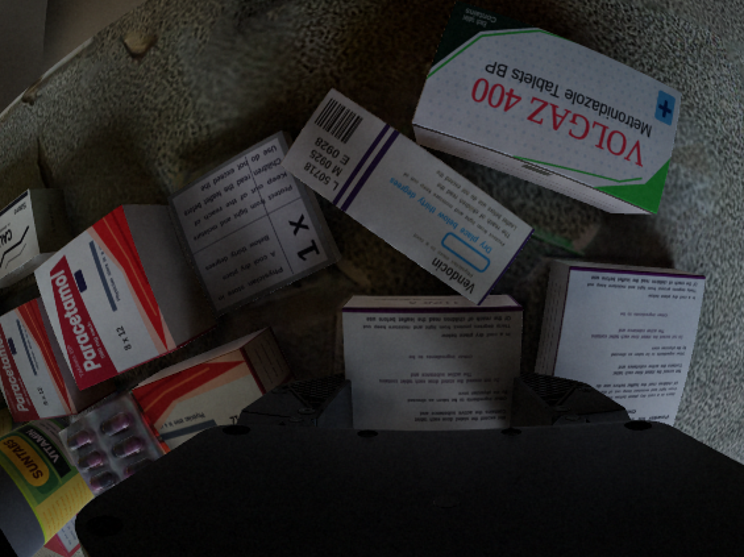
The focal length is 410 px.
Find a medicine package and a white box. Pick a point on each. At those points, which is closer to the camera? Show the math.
Medicine package: at (258, 236), depth ~ 18.2 cm
White box: at (414, 178), depth ~ 15.1 cm
Compare the depths: 15.1 < 18.2
Answer: white box
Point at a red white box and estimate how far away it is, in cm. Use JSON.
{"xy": [115, 281], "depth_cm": 15.4}
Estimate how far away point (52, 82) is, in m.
0.19
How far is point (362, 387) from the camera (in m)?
0.16
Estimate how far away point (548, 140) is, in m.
0.15
